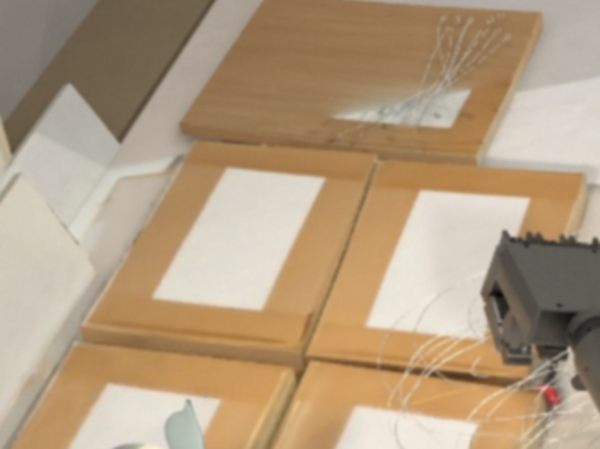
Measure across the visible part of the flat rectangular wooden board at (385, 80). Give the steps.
Real span ≈ 40.1 cm
Opposite edges: (215, 68), (516, 90)
Apparent span = √((516 − 215)² + (90 − 68)²) = 302 px
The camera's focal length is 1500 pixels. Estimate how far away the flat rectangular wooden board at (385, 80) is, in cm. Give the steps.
Depth = focal length × real span ÷ apparent span = 1500 × 40.1 ÷ 302 = 199.2 cm
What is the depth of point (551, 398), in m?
1.47
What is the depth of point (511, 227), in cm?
163.9
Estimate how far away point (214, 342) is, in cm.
154.6
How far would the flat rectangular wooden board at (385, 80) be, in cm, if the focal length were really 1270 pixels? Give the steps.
Depth = focal length × real span ÷ apparent span = 1270 × 40.1 ÷ 302 = 168.6 cm
